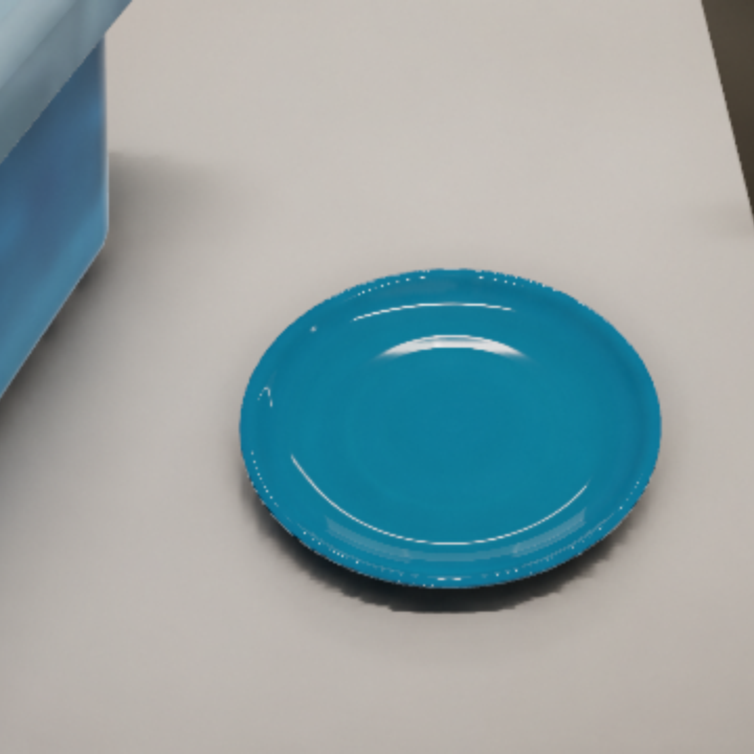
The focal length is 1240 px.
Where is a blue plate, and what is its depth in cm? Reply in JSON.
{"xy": [386, 466], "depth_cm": 29.0}
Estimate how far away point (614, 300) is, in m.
0.336
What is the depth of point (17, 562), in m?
0.274
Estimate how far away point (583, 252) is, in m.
0.350
